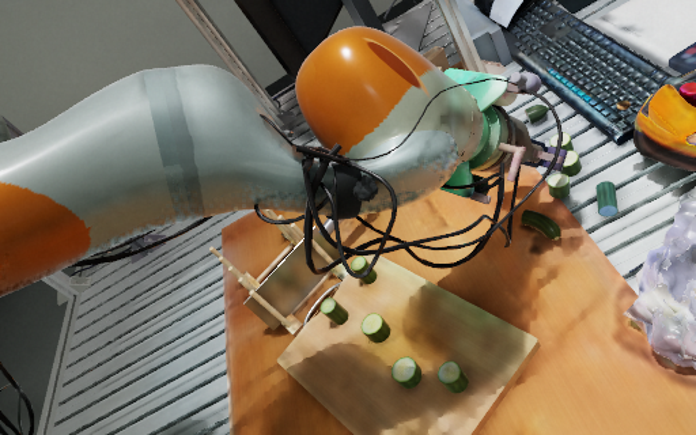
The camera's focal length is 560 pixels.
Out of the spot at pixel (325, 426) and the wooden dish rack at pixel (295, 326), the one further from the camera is the wooden dish rack at pixel (295, 326).
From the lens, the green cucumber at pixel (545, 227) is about 782 millimetres away.
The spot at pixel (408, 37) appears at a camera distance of 1344 millimetres.
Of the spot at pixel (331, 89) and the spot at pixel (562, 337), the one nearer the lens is the spot at pixel (331, 89).
